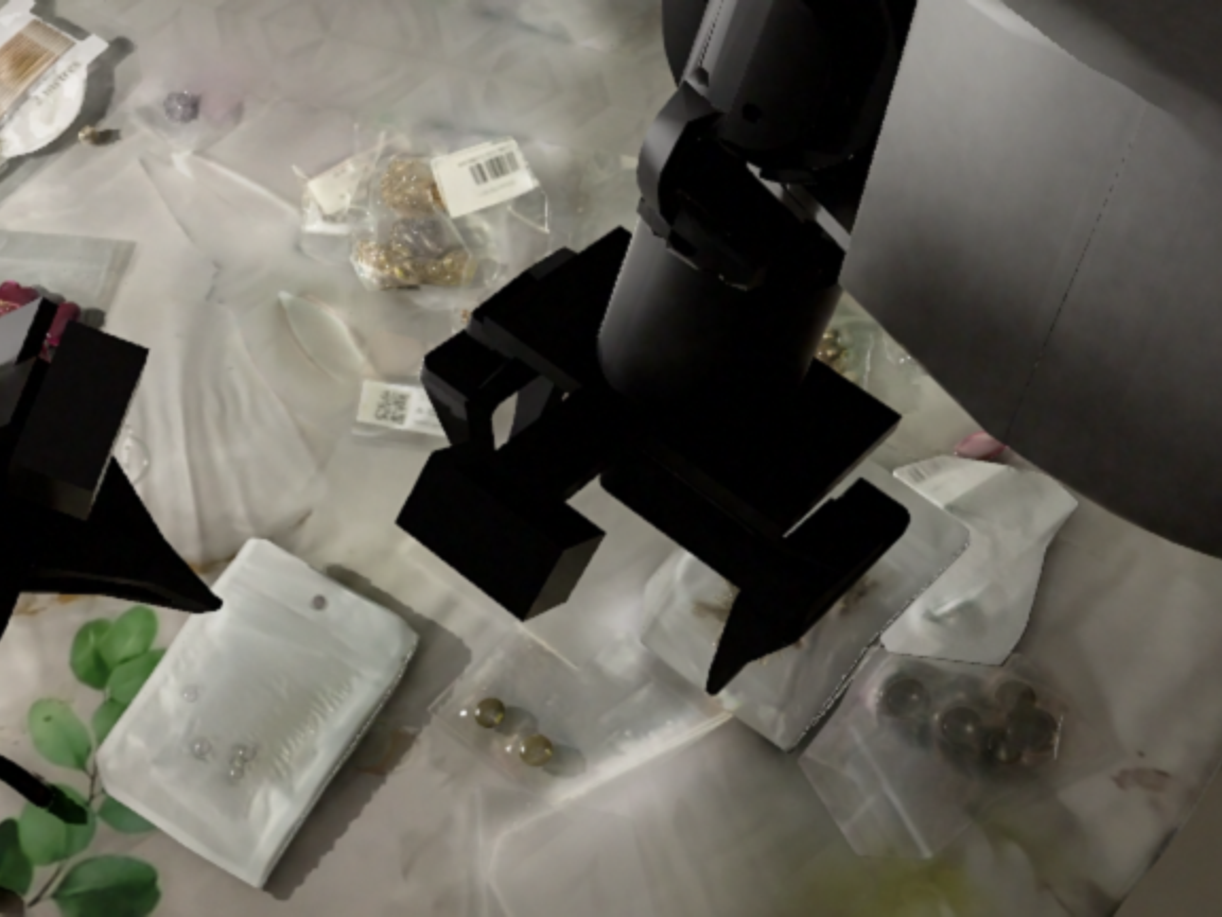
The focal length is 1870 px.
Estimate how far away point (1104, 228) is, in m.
0.348
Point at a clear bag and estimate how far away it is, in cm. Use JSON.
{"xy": [533, 703], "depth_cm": 64.6}
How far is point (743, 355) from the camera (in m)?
0.480
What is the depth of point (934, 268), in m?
0.390
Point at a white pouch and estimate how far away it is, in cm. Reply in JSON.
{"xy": [276, 669], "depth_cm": 65.3}
